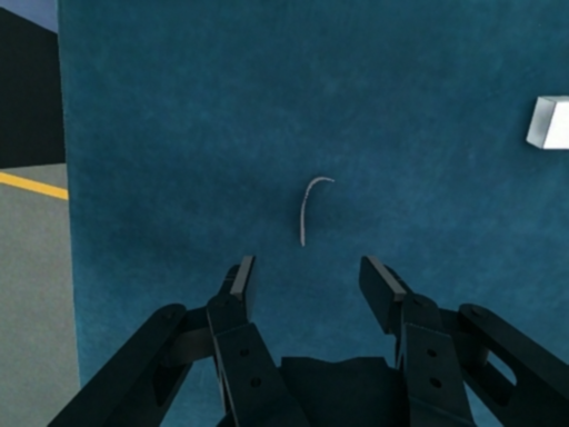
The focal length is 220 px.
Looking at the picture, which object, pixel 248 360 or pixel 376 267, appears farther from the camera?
pixel 376 267

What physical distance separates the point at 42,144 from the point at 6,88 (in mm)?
62

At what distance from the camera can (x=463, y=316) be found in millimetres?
81

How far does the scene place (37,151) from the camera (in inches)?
9.76

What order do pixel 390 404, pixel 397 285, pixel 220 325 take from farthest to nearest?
1. pixel 397 285
2. pixel 220 325
3. pixel 390 404

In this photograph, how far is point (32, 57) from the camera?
0.707 feet

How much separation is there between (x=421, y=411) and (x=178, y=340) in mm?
75

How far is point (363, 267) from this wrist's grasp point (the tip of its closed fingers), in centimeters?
3.2

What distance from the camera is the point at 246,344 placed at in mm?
63

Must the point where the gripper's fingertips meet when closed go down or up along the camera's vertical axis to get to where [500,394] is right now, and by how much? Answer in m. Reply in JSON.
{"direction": "down", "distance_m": 0.025}

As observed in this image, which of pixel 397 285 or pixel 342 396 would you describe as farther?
pixel 397 285

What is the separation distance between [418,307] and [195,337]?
0.09 metres

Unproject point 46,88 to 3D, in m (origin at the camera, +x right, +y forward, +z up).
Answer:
(-0.252, 0.235, 0.132)

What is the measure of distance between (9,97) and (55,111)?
1.72 inches

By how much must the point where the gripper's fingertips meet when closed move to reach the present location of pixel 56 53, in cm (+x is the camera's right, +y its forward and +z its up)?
(-25.4, 10.1, 20.2)

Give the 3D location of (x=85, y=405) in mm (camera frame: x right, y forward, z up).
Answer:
(-47, 53, -45)

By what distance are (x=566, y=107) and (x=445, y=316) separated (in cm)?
20.5

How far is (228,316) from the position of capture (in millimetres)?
81

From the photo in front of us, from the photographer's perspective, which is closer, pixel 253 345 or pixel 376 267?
pixel 253 345

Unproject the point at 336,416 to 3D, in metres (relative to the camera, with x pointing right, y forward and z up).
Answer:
(0.012, 0.052, -0.047)

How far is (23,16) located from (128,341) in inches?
28.75

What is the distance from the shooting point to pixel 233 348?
0.203ft

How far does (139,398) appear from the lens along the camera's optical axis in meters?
0.06

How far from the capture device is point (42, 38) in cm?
21.8

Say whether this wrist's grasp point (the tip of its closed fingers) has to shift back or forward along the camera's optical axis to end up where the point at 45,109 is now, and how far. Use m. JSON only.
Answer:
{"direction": "forward", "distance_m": 0.109}

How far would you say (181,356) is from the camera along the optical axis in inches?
3.23

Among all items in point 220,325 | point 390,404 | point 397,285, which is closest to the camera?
point 390,404
